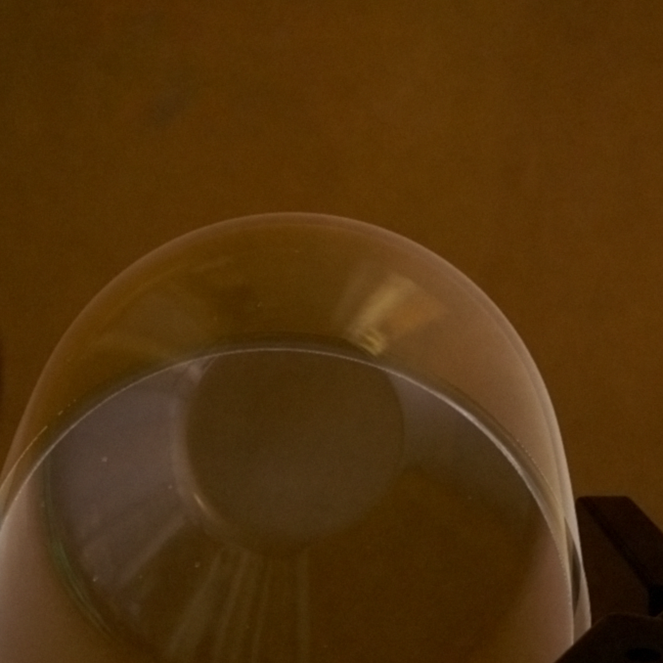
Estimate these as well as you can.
From where the picture was taken, the surface at (110, 273) is about eleven inches away.
The surface at (45, 8) sits eleven inches from the camera.
Judging by eye, the surface at (452, 119) is eleven inches from the camera.
The photo places the surface at (609, 0) at a depth of eleven inches.
From where the picture was taken, the surface at (56, 292) is about eleven inches away.
